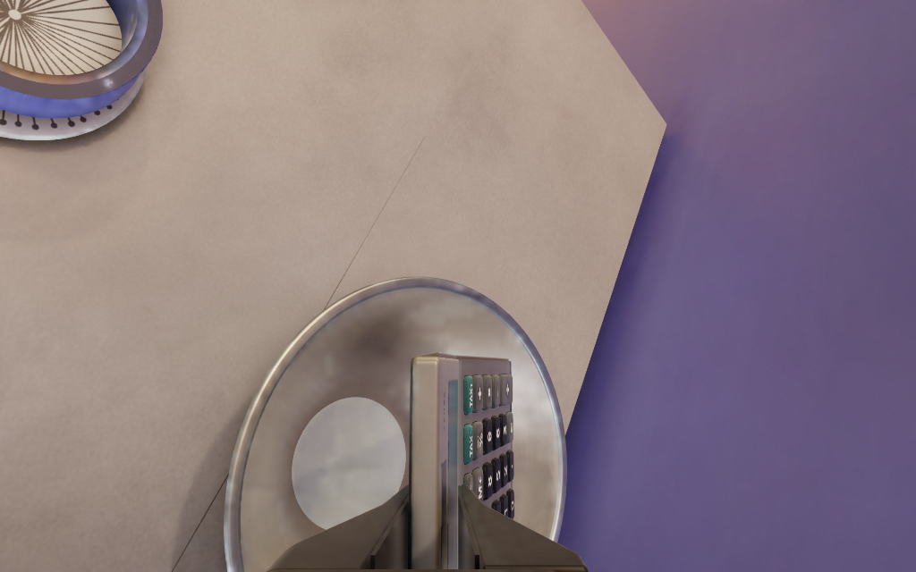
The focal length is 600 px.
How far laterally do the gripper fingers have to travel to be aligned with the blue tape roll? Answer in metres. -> My estimate is 0.144 m to the left.
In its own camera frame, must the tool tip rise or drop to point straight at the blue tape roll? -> Up, in its own frame.
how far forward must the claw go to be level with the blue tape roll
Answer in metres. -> 0.035 m from the fingertips.
